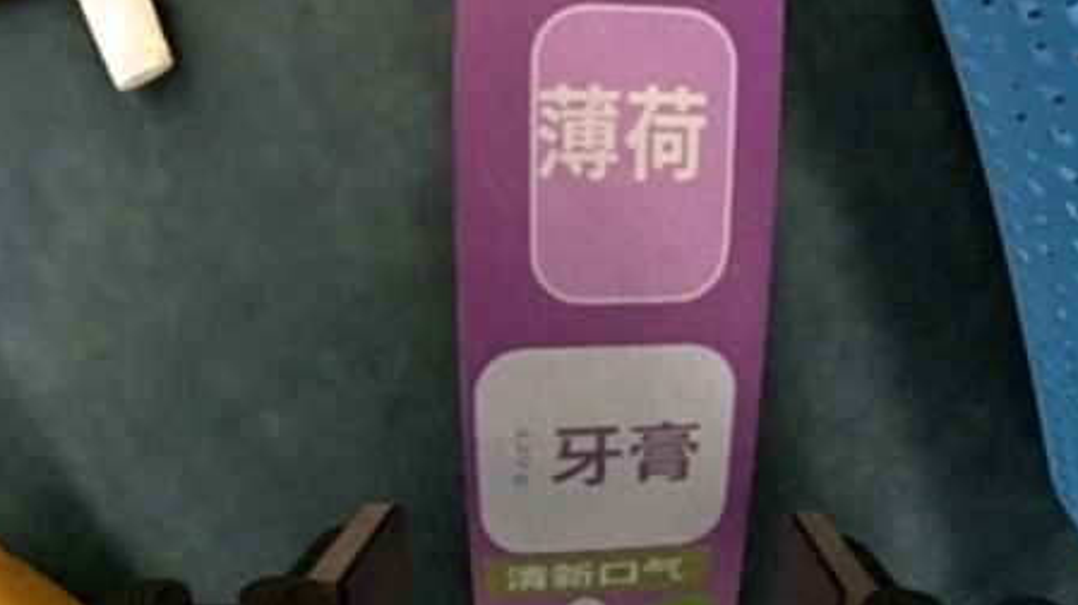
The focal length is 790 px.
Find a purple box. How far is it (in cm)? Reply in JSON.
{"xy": [632, 166], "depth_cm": 13.0}
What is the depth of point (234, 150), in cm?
15.2
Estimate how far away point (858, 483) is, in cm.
19.6
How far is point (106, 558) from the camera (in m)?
0.174
